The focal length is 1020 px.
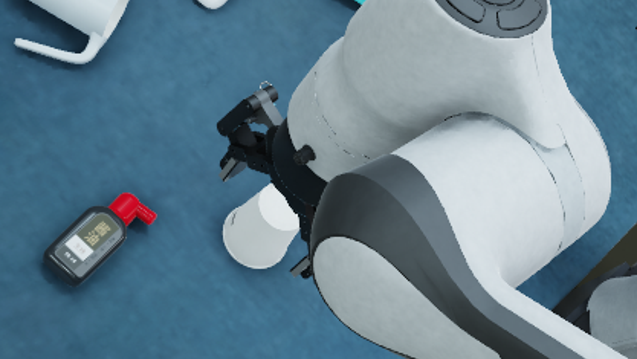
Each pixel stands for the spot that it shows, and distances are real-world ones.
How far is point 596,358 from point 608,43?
3.570 ft

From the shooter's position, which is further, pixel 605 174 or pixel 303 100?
pixel 303 100

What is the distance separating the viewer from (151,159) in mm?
1102

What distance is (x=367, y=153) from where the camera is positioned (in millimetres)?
597

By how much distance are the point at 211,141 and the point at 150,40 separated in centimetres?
13.7

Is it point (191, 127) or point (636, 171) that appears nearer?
point (191, 127)

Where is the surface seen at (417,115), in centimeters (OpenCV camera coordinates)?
(5.4, -3.5, 55.3)

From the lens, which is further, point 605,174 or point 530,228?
point 605,174

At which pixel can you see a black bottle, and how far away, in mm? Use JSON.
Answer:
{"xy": [89, 232], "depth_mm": 1010}

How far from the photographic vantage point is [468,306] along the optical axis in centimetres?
46.3

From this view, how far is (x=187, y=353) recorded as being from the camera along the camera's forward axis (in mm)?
1030

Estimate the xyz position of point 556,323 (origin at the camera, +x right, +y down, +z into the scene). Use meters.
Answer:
(0.108, 0.065, 0.459)

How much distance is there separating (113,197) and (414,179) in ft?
2.079

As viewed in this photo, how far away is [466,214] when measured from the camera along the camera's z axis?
0.486 metres

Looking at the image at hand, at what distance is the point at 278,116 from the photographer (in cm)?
71.8

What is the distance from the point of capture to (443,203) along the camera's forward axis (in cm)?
48.5

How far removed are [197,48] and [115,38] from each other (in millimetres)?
95

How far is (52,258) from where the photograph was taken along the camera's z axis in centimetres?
98.9
